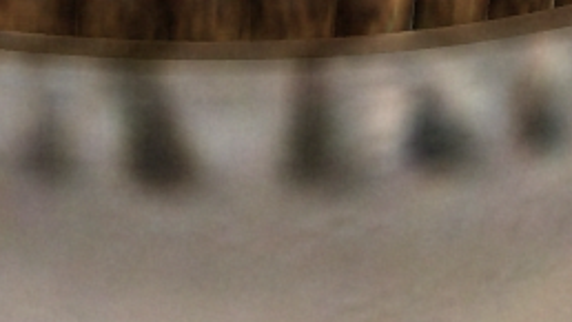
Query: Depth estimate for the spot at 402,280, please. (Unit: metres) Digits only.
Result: 0.079
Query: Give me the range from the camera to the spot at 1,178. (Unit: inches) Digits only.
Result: 2.9
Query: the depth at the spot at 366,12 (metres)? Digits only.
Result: 0.075
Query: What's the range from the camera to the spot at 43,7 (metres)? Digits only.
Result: 0.073
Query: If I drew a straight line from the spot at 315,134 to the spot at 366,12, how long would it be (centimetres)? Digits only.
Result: 0.7
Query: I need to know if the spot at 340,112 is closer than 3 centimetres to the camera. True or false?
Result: false
